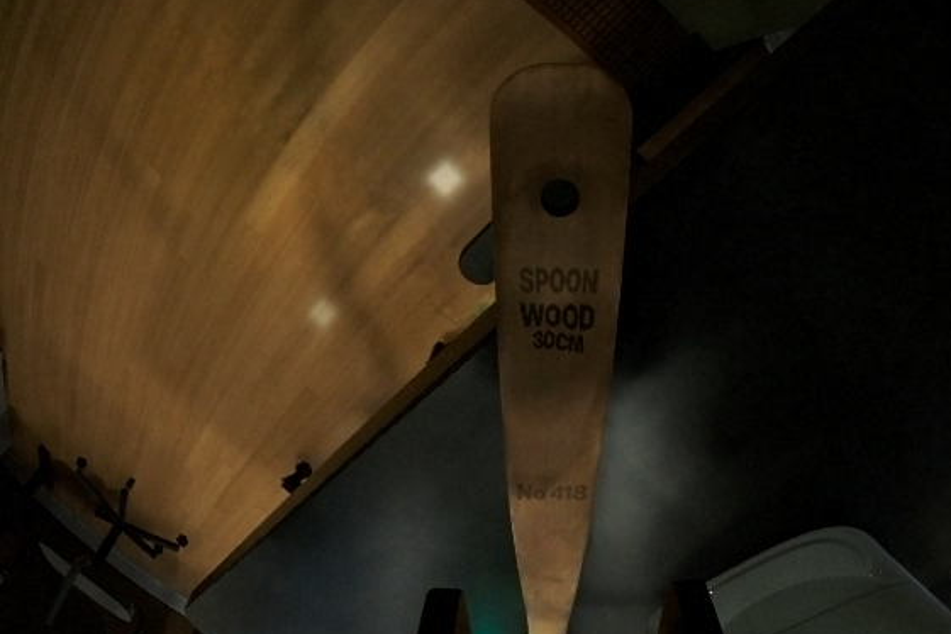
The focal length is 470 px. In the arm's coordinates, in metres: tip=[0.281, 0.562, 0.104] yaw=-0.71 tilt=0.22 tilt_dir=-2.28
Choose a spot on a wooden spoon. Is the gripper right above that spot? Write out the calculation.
Wooden spoon: at (529, 148)
Where the gripper would land: (561, 504)
Error right in the image ~ -0.007 m
Error up in the image ~ 0.081 m
Image right, in the arm's axes = (cos(yaw), sin(yaw)) = (cos(-0.71), sin(-0.71)) = (0.758, -0.652)
Image up, in the arm's axes = (-sin(yaw), cos(yaw)) = (0.652, 0.758)
Move = error right * image right + error up * image up = -0.007 * (0.758, -0.652) + 0.081 * (0.652, 0.758) = (0.048, 0.066) m
Target = tip + move = (0.281, 0.562) + (0.048, 0.066) = (0.329, 0.628) m
Distance to move = sqrt(0.048**2 + 0.066**2) = 0.082 m
Lined up (within 0.02 m)? 0.082 >= 0.02, so no
